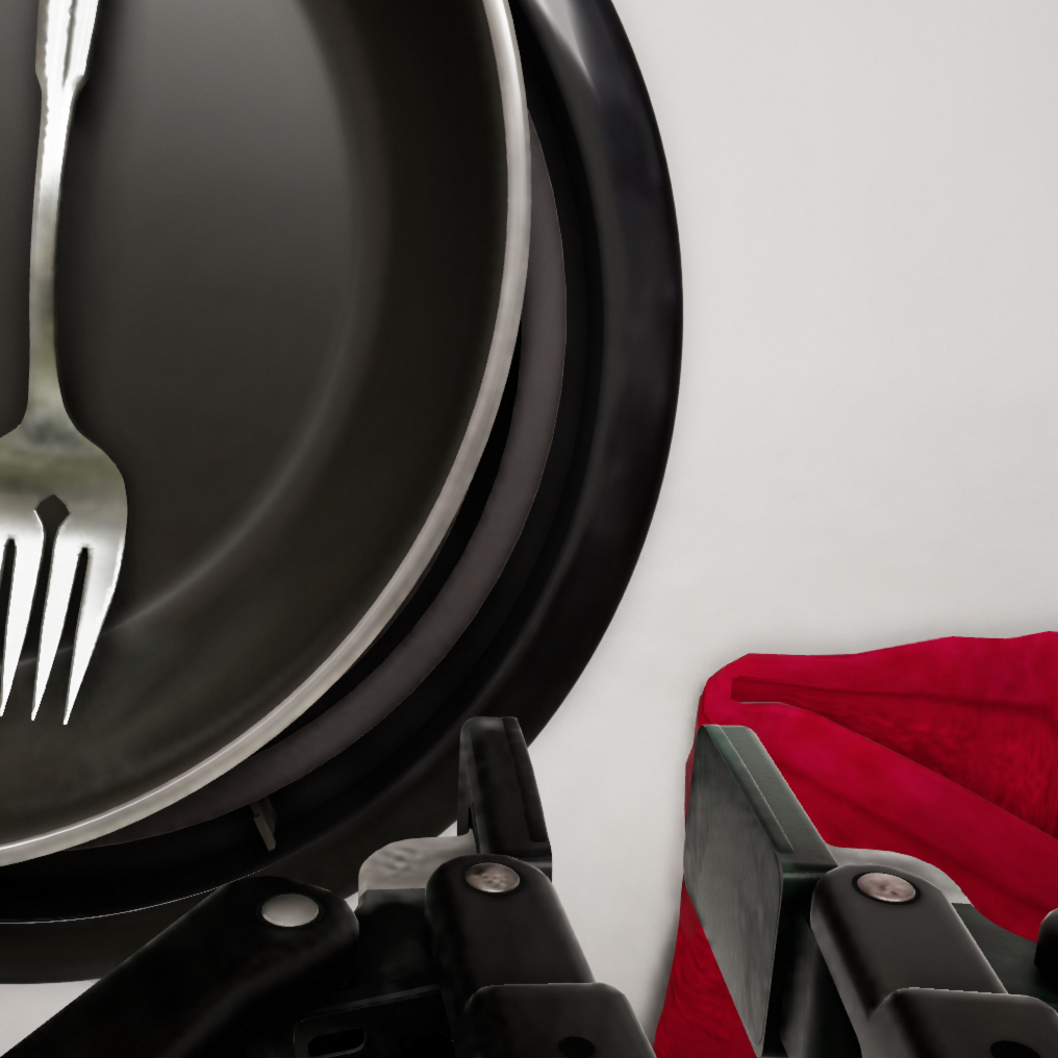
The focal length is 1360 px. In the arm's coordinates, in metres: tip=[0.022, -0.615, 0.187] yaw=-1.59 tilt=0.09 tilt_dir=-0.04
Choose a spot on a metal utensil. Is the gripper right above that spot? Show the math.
Metal utensil: at (72, 25)
Where the gripper would land: (515, 628)
Error right in the image ≈ -0.078 m
Error up in the image ≈ 0.100 m
Image right, in the arm's axes = (cos(yaw), sin(yaw)) = (cos(-1.59), sin(-1.59)) = (-0.019, -1.000)
Image up, in the arm's axes = (-sin(yaw), cos(yaw)) = (1.000, -0.019)
Move = error right × image right + error up × image up = -0.078 × (-0.019, -1.000) + 0.100 × (1.000, -0.019) = (0.101, 0.076) m
Goal = tip + move = (0.022, -0.615) + (0.101, 0.076) = (0.123, -0.539) m
Length of the move = √(0.101² + 0.076²) = 0.126 m
Lined up (within 0.02 m)? 0.126 ≥ 0.02, so no
